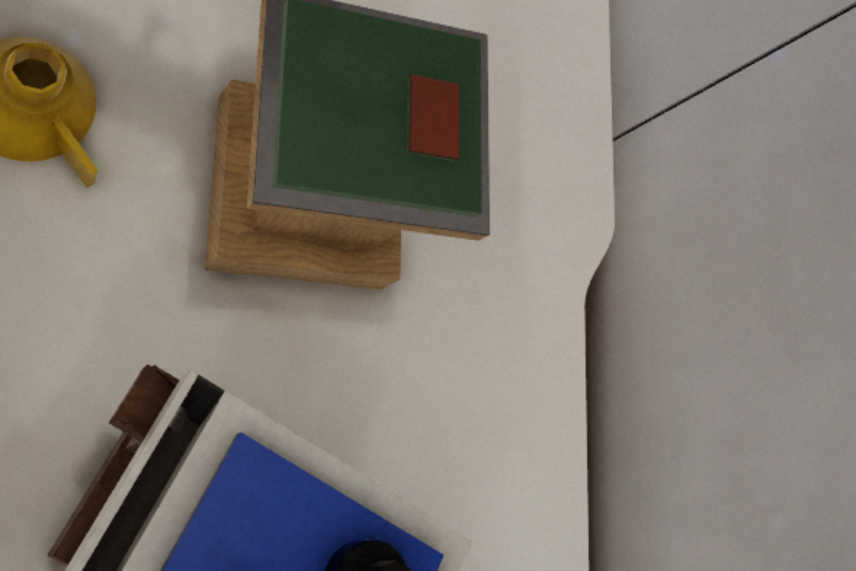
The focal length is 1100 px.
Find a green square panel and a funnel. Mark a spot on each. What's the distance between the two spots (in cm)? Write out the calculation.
Green square panel: pixel (381, 137), depth ≈ 52.3 cm
Funnel: pixel (28, 114), depth ≈ 57.5 cm
Gap in the image plane ≈ 18.8 cm
Depth gap = 57.5 - 52.3 = 5.2 cm
Total distance = √(gap in the image plane² + depth gap²) = √(18.8² + 5.2²) = 19.5 cm
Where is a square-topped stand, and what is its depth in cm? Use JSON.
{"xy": [266, 220], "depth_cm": 58.8}
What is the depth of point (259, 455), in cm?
45.1
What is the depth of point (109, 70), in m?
0.632
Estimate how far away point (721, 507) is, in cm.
60.7
